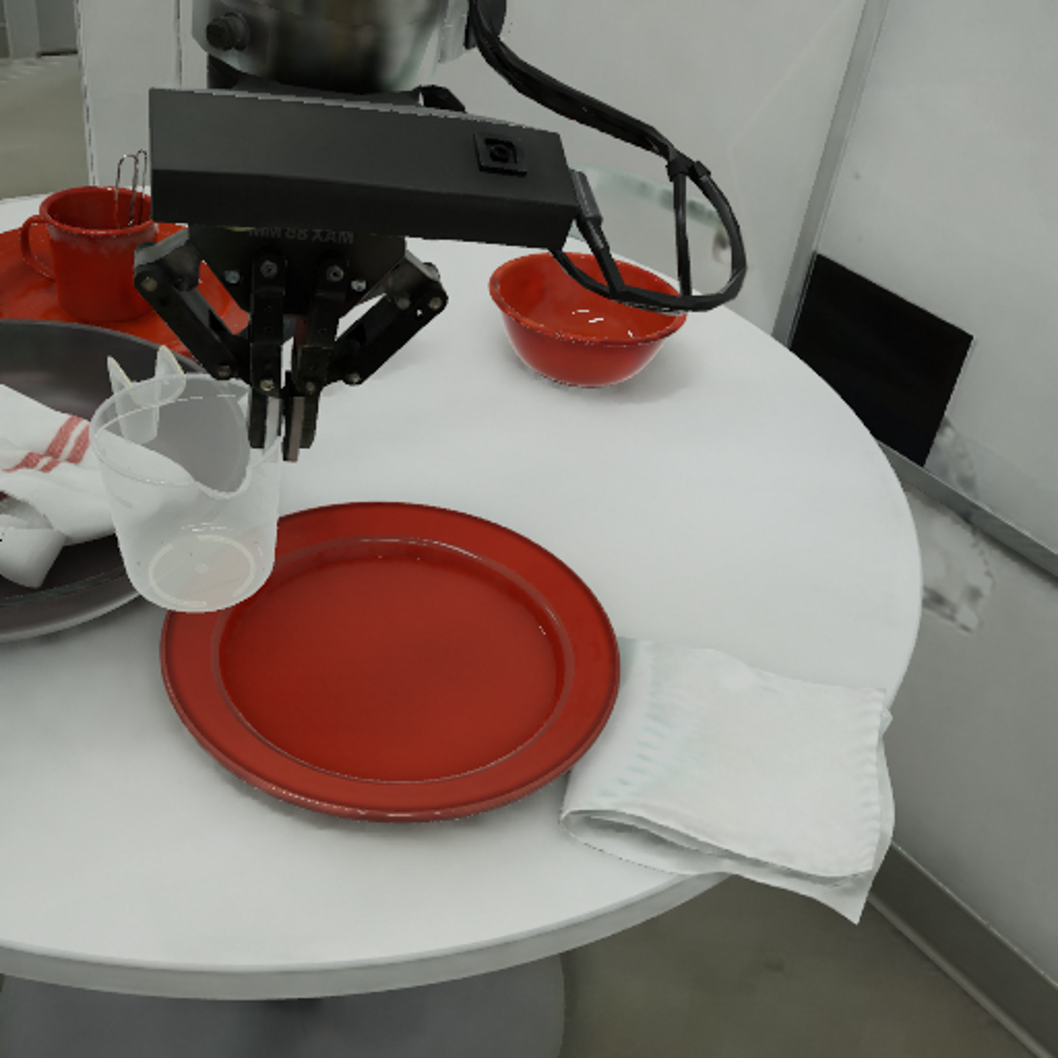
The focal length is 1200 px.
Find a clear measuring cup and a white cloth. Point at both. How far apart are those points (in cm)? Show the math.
Clear measuring cup: pixel (158, 486), depth ≈ 49.3 cm
White cloth: pixel (705, 765), depth ≈ 63.8 cm
Difference in the image plane ≈ 28.6 cm
Depth difference = 63.8 - 49.3 = 14.5 cm
Total distance = √(difference in the image plane² + depth difference²) = √(28.6² + 14.5²) = 32.1 cm
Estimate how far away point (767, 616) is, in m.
0.779
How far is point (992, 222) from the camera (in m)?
1.129
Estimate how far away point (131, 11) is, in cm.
200.9
